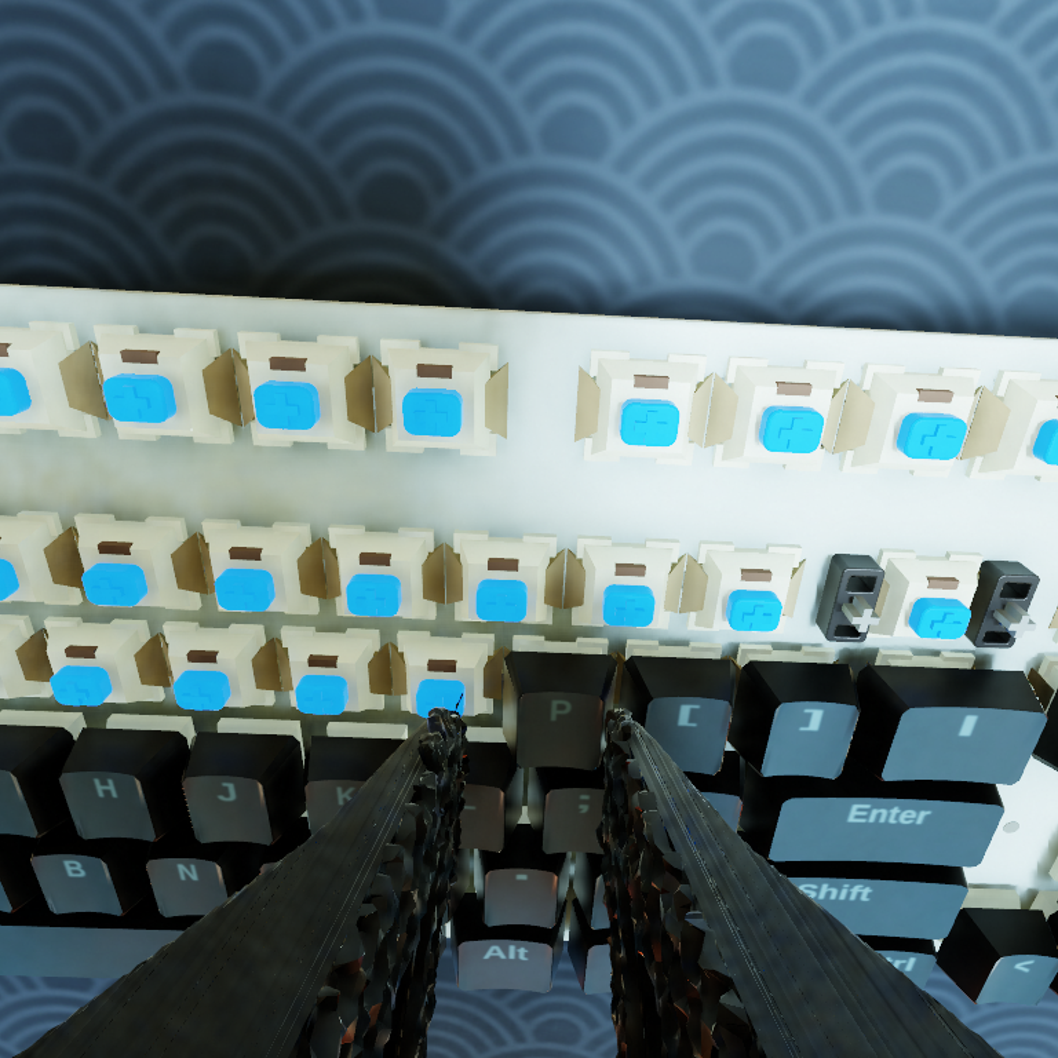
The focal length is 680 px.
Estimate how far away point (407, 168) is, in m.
0.119
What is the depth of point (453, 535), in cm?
10.4
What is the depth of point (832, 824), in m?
0.112
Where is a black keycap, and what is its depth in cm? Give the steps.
Position in the image: (546, 719)
Endpoints: (556, 765), (561, 653)
Span in pixels = √((561 - 556)² + (765 - 653)²) = 112 px
Actual span ≈ 1.7 cm
Distance = focal length · actual span / span in pixels = 680 · 1.7 / 112 = 10.3 cm
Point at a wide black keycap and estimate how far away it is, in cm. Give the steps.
Position in the image: (894, 729)
Endpoints: (946, 779), (950, 668)
Span in pixels = √((950 - 946)² + (779 - 668)²) = 111 px
Actual span ≈ 1.7 cm
Distance = focal length · actual span / span in pixels = 680 · 1.7 / 111 = 10.4 cm
